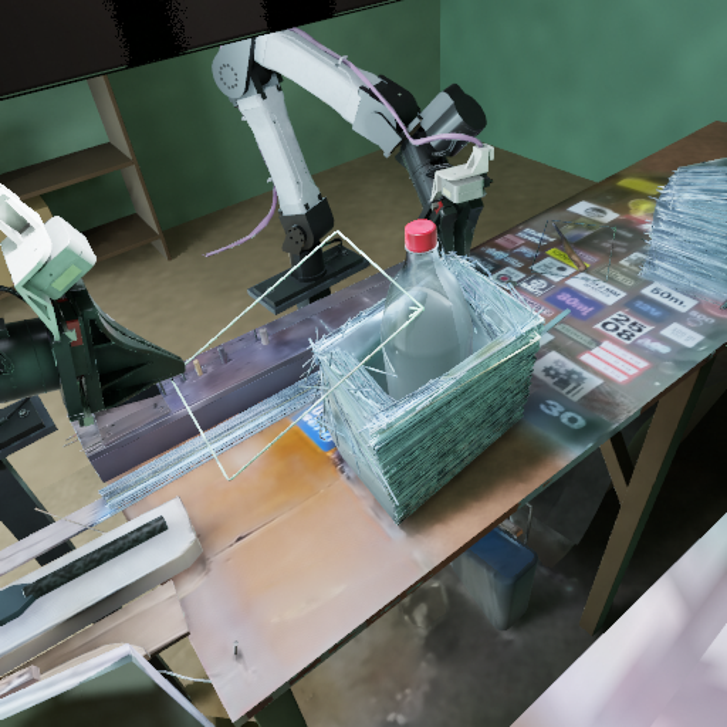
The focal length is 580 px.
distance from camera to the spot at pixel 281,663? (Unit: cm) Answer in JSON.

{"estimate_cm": 58.2}

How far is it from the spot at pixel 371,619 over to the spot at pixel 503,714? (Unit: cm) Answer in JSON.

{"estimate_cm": 108.1}

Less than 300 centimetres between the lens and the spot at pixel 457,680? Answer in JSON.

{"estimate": true}

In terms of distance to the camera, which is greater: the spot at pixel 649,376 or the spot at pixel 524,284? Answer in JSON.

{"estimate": "spot at pixel 524,284"}

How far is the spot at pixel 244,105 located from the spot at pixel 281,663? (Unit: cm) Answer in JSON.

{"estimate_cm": 78.0}

